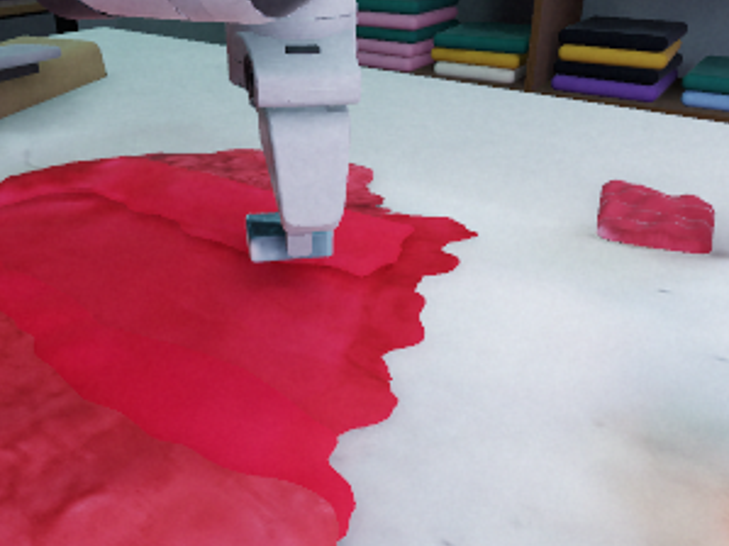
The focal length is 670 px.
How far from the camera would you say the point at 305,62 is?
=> about 0.383 m
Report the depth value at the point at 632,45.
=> about 1.833 m
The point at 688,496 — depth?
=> about 0.357 m
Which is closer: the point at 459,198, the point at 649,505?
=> the point at 649,505
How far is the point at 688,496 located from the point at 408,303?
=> about 0.217 m
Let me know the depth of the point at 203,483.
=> about 0.335 m
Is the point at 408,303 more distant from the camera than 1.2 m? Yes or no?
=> no
